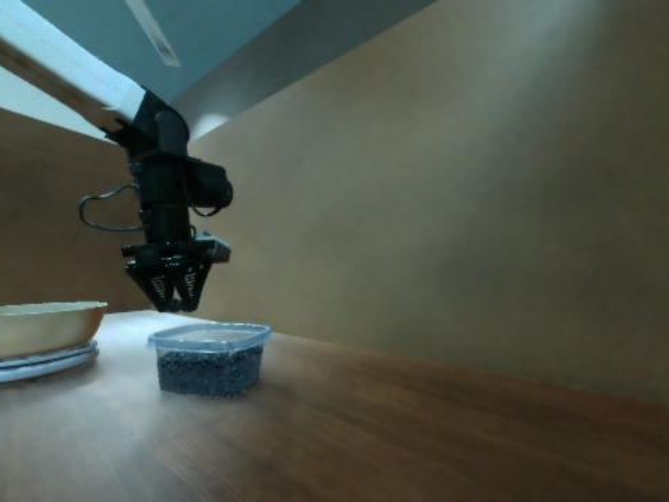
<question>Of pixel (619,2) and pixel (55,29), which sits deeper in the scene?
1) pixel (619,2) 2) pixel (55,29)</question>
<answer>1</answer>
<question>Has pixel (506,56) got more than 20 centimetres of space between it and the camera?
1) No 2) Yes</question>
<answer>2</answer>
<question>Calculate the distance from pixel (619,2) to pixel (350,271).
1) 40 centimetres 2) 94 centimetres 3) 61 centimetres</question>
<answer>3</answer>
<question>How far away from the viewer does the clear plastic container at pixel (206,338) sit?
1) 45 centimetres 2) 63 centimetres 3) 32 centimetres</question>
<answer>1</answer>
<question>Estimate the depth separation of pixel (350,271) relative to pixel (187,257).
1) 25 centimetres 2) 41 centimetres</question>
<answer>1</answer>
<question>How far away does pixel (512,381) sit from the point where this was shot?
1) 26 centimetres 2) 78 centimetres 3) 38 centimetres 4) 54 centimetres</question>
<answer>3</answer>
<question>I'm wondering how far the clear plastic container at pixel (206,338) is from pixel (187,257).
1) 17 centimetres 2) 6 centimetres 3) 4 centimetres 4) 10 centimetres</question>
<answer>1</answer>
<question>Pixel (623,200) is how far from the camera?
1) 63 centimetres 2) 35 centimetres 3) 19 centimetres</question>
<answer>2</answer>
